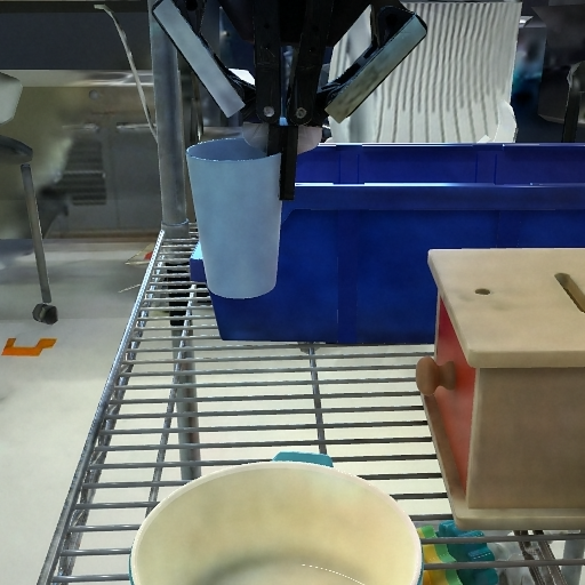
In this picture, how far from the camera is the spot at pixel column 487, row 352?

Around 0.427 meters

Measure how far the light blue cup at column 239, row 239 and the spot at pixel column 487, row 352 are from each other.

Around 0.136 meters

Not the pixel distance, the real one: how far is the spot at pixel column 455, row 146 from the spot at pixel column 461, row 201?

Around 0.128 meters

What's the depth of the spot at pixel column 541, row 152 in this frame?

Around 0.723 meters

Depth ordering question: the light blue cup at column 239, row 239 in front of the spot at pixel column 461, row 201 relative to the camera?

Yep

